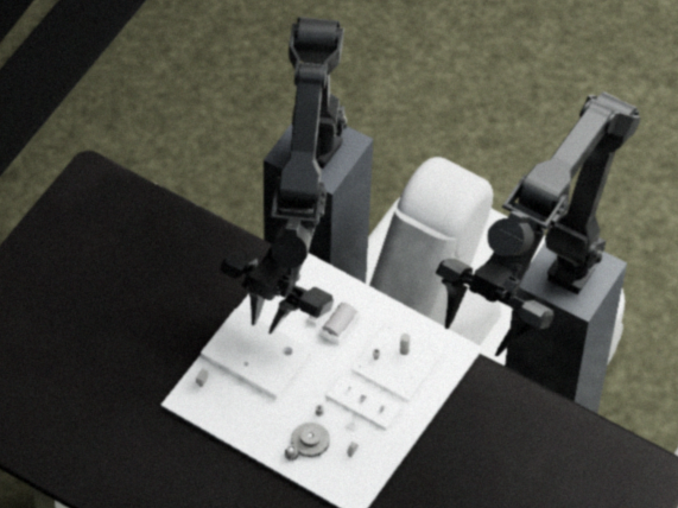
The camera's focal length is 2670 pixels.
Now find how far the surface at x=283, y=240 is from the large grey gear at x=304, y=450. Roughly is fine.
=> About 0.3m
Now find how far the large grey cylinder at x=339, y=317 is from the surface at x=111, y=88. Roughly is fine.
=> About 1.5m
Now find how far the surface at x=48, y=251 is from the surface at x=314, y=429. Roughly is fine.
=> About 0.6m
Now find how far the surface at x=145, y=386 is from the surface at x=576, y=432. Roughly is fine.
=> About 0.7m
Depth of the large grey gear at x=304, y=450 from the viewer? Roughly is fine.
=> About 4.3m
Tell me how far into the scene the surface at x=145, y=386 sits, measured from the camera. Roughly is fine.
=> About 4.4m
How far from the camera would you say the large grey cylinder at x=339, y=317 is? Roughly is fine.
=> About 4.4m
